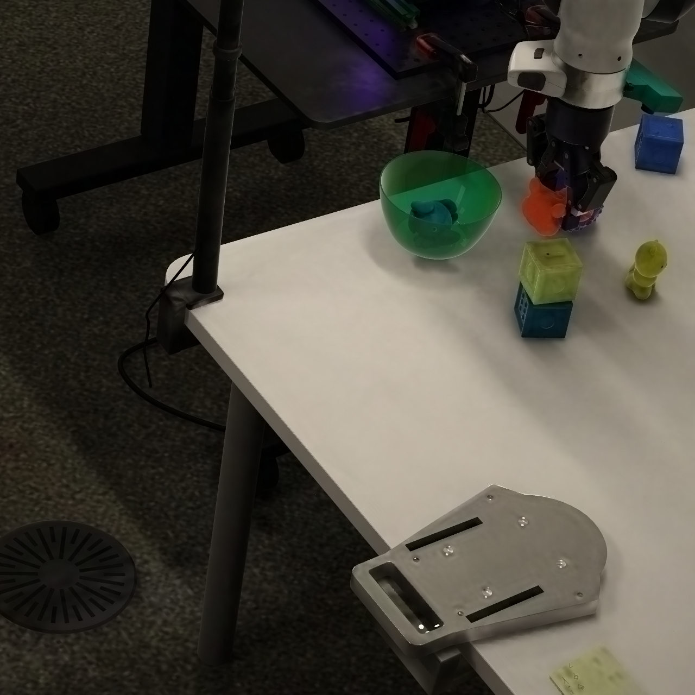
Q: In the actual world, the yellow toy at pixel (x=637, y=276) is how far from the grey metal plate at pixel (x=468, y=573)? A rough figure will do.
A: around 0.6 m
Q: Okay, how far behind the yellow-green block at pixel (x=558, y=270) does pixel (x=25, y=242) sit? A rough figure will do.
A: around 1.1 m
Q: how far is pixel (x=128, y=693) from the orange toy at pixel (x=539, y=216) in real life
A rough figure will do.
A: around 0.9 m
